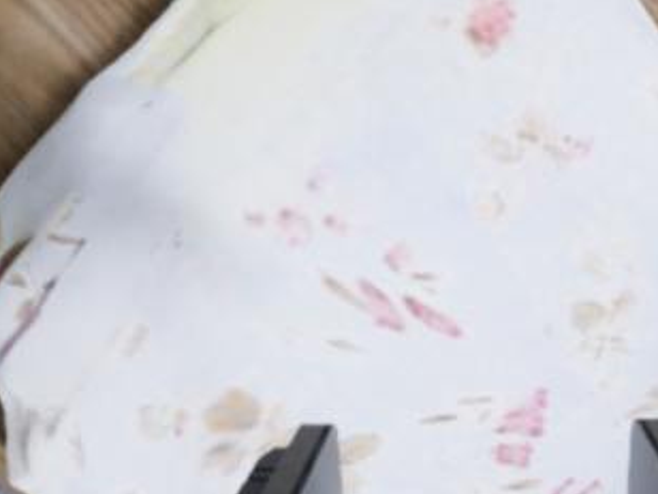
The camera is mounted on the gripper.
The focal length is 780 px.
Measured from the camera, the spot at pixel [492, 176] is 335 mm away.
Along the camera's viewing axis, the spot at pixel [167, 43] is 320 mm out.
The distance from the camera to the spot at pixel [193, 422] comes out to 343 mm.
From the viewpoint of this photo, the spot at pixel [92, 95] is 321 mm away.
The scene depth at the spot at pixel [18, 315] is 315 mm.
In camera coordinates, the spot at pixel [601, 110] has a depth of 339 mm.
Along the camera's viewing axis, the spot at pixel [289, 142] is 316 mm out.
